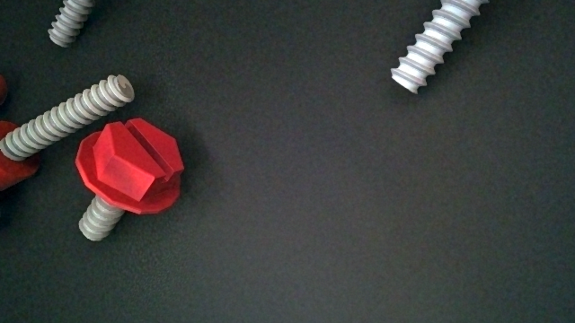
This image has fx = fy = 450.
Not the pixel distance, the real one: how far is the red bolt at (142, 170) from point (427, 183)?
Roughly 3 inches in a straight line.
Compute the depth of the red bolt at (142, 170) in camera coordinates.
About 5 inches.
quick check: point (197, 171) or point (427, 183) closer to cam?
Point (427, 183).
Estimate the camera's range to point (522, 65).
5 inches, roughly.
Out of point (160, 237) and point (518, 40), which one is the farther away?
Point (160, 237) is more distant.
